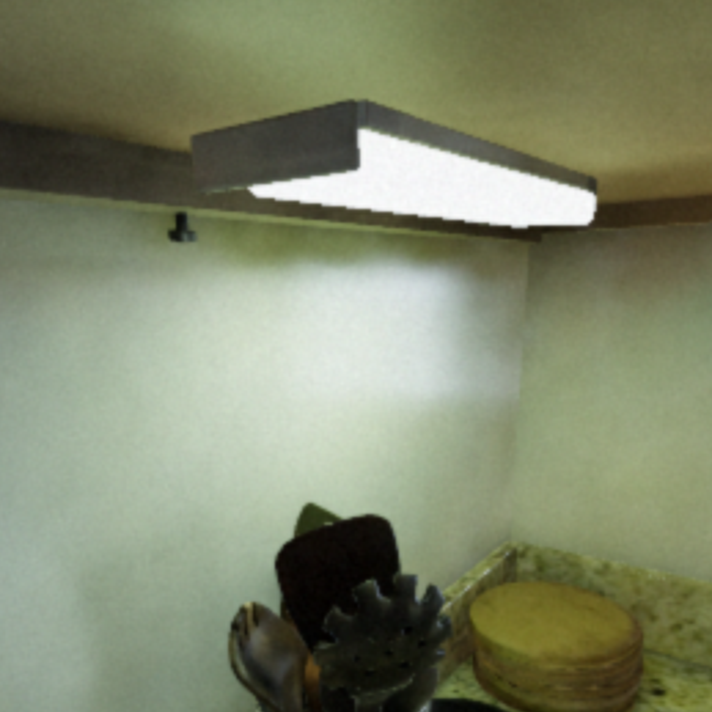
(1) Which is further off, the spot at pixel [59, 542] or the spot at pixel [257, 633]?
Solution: The spot at pixel [257, 633].
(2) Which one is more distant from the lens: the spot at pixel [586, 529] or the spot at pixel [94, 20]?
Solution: The spot at pixel [586, 529].
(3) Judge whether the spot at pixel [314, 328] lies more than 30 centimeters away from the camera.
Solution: Yes.
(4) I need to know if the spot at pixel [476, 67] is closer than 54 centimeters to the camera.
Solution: Yes.
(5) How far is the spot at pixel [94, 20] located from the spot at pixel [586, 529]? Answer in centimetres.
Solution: Approximately 74.3 centimeters.
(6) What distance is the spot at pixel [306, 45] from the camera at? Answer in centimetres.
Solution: Approximately 23.0 centimeters.
